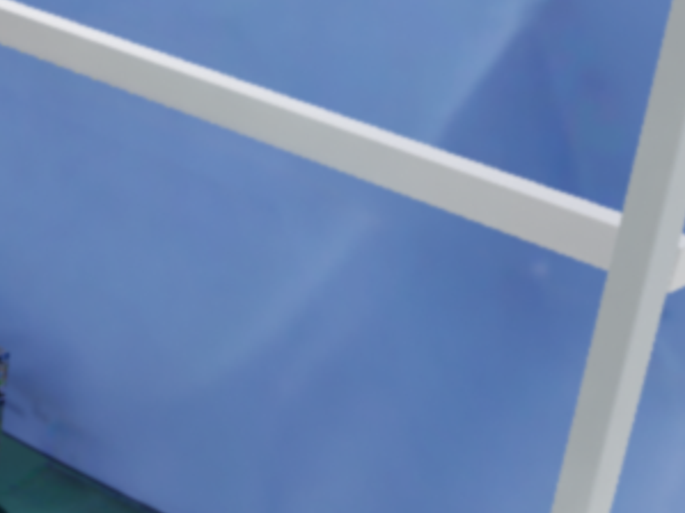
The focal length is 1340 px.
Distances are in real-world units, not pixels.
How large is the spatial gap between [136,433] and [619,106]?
0.569 m

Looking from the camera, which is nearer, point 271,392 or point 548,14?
point 548,14

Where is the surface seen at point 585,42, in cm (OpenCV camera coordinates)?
(17.2, -15.1, 96.9)

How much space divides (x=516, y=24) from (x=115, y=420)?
0.554 m

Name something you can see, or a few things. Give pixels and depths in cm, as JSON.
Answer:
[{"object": "white rail", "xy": [266, 120], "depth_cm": 91.7}]

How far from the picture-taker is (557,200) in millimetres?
809

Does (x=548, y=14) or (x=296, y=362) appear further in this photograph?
(x=296, y=362)

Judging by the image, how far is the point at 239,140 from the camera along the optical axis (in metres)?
1.148

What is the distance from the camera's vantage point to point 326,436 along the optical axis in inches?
45.25

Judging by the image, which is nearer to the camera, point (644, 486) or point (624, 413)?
point (624, 413)

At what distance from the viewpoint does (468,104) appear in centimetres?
102.5

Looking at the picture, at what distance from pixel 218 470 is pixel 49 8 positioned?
1.483 feet

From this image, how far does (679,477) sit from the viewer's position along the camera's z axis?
0.972 meters

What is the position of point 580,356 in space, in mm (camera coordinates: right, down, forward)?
(179, 75, 1006)

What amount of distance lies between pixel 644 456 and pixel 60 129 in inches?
24.35

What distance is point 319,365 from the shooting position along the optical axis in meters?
1.141

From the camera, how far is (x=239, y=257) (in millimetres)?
1170

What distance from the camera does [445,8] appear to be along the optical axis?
1.022 meters
